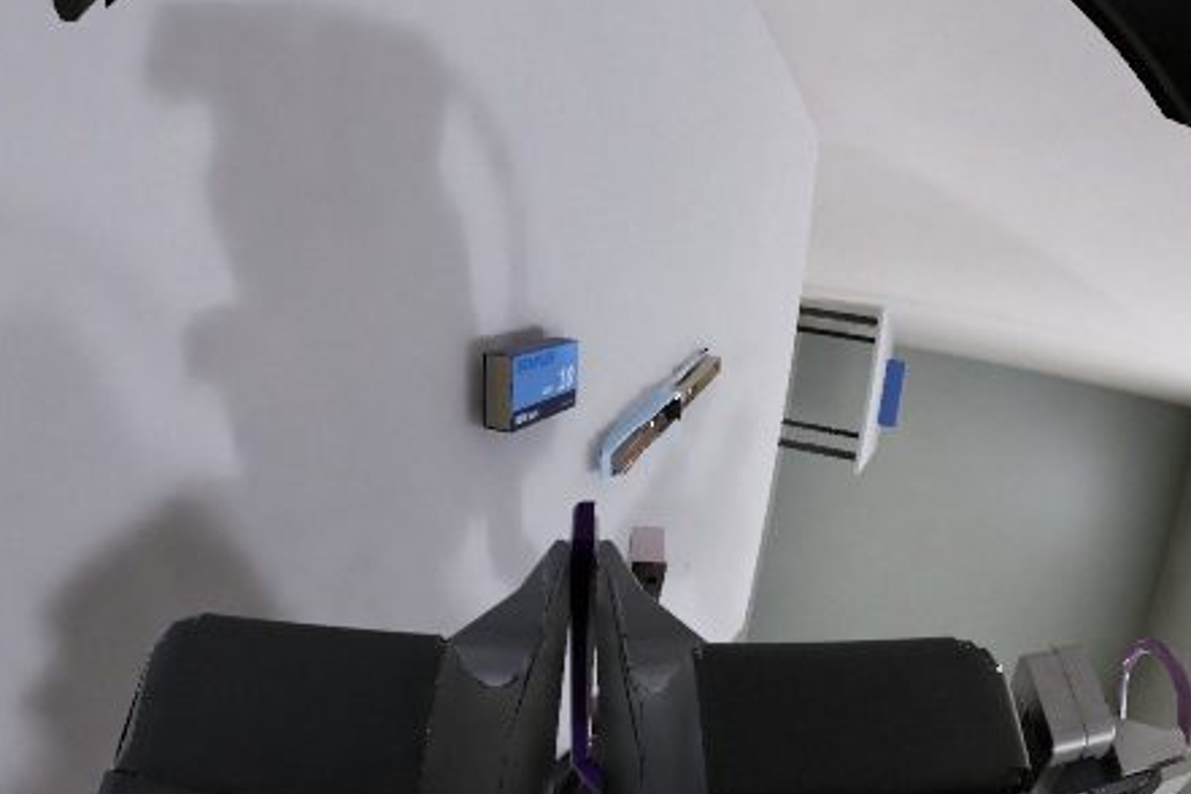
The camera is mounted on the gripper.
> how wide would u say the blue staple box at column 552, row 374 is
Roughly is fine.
3 cm
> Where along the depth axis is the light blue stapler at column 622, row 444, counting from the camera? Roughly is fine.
36 cm
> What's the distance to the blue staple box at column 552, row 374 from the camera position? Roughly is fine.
27 cm
